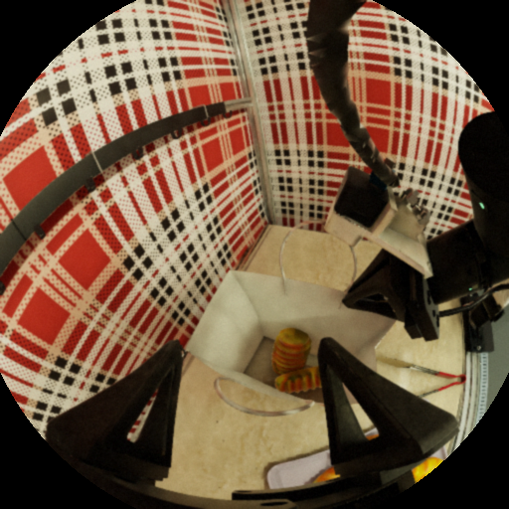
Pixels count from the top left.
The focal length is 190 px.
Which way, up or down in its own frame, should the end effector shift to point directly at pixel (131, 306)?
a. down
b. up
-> a
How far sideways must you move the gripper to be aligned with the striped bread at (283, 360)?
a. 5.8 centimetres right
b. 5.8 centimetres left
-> a
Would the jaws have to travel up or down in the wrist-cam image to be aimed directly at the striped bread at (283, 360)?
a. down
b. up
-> a
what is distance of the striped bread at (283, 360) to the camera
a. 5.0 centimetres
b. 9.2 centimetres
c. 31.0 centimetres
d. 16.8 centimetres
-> c
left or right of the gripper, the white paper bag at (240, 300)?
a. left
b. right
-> a
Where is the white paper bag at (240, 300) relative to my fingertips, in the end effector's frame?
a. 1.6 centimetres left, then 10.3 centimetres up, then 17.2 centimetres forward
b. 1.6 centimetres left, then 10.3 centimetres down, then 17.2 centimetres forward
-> b
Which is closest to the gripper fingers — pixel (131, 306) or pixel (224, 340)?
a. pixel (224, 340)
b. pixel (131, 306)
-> a
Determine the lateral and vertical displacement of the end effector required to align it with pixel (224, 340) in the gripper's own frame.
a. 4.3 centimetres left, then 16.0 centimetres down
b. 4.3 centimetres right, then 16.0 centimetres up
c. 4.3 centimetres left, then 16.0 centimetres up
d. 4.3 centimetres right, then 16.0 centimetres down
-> a
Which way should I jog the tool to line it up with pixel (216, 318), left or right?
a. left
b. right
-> a
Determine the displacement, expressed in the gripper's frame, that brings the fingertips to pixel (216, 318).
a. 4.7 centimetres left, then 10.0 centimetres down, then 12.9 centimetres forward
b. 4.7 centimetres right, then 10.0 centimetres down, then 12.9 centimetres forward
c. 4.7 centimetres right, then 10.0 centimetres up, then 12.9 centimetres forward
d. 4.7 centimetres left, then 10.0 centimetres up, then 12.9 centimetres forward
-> a
